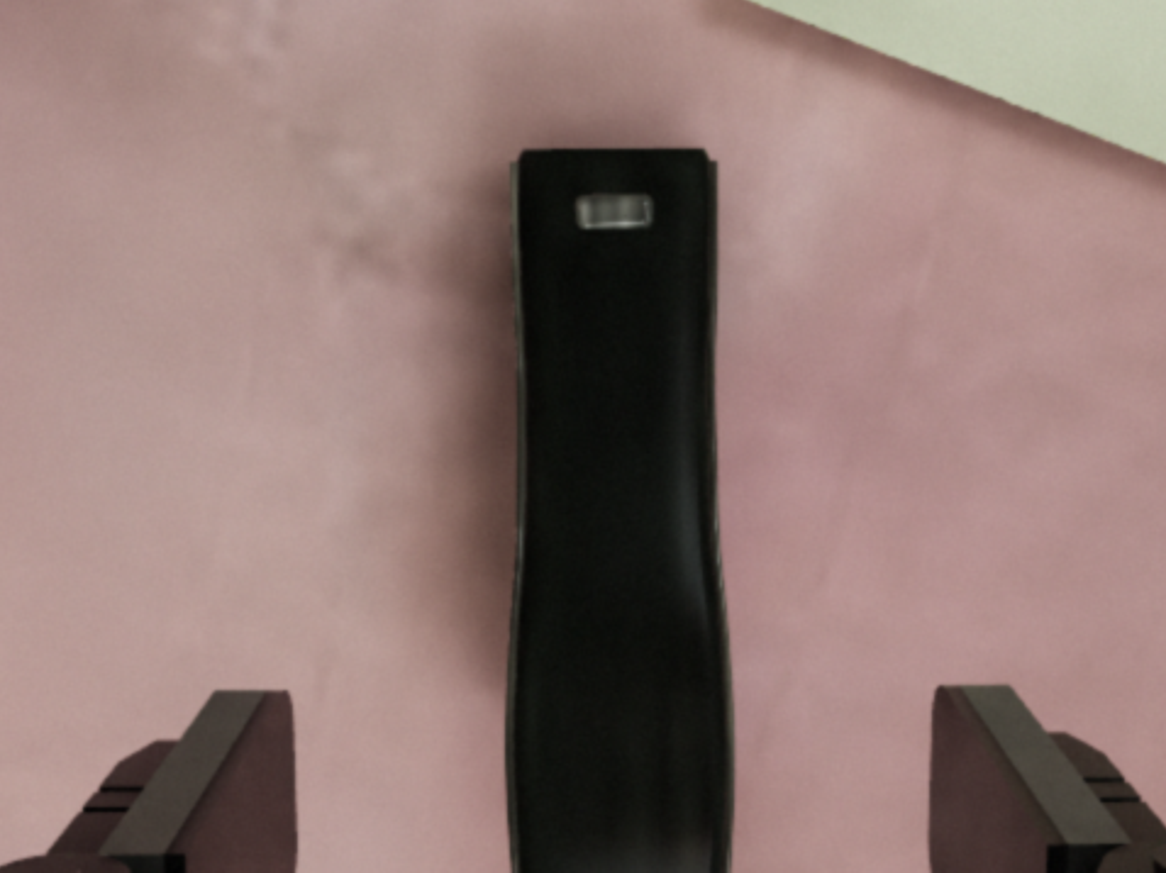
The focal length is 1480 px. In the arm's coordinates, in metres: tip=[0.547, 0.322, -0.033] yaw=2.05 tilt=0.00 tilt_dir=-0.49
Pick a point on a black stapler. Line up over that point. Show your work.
Black stapler: at (608, 771)
Spot straight below the gripper: (611, 616)
Offset right in the image ~ -0.001 m
Offset up in the image ~ -0.021 m
Image right, in the arm's axes = (cos(yaw), sin(yaw)) = (cos(2.05), sin(2.05)) = (-0.461, 0.887)
Image up, in the arm's axes = (-sin(yaw), cos(yaw)) = (-0.887, -0.461)
Move = offset right * image right + offset up * image up = -0.001 * (-0.461, 0.887) + (-0.021) * (-0.887, -0.461) = (0.019, 0.009) m
Goal = tip + move = (0.547, 0.322) + (0.019, 0.009) = (0.566, 0.331) m
Distance to move = sqrt(0.019**2 + 0.009**2) = 0.021 m
Already lined up (within 0.02 m)? 0.021 >= 0.02, so no
